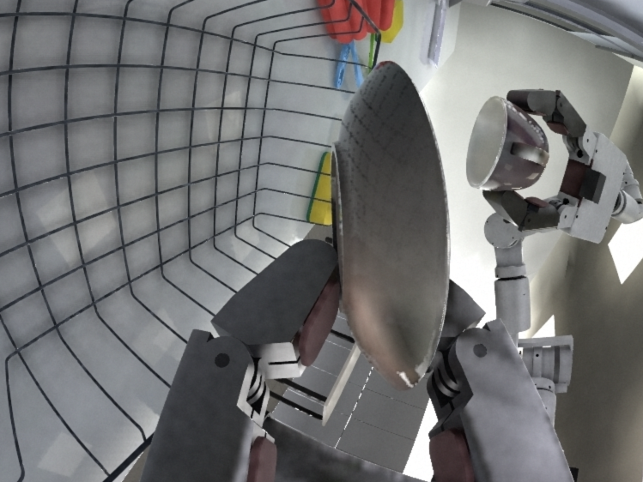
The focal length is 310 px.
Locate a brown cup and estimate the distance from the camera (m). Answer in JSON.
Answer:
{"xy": [499, 146], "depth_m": 0.319}

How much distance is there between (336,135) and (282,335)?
41.8cm

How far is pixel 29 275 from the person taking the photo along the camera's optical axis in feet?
0.364

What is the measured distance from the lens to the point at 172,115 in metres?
0.177

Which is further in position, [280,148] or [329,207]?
[329,207]

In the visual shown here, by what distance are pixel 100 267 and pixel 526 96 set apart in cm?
39.6

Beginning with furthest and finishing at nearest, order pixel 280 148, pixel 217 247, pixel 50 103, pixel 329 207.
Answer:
1. pixel 329 207
2. pixel 280 148
3. pixel 217 247
4. pixel 50 103

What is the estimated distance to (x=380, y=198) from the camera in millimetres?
87

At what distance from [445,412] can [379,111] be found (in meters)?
0.108

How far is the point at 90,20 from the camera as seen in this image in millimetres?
95

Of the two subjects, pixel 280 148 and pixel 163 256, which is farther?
pixel 280 148

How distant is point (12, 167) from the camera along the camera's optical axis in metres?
0.088

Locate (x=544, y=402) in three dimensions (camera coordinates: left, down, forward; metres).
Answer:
(-0.489, 0.353, 0.475)

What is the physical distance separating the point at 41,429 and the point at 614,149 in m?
0.696

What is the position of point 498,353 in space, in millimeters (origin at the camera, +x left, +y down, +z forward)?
(-57, 36, 82)

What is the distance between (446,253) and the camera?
0.072m

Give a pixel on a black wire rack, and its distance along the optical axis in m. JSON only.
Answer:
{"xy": [107, 481], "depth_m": 0.093}

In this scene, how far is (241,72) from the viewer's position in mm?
221

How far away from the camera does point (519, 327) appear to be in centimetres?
60.2
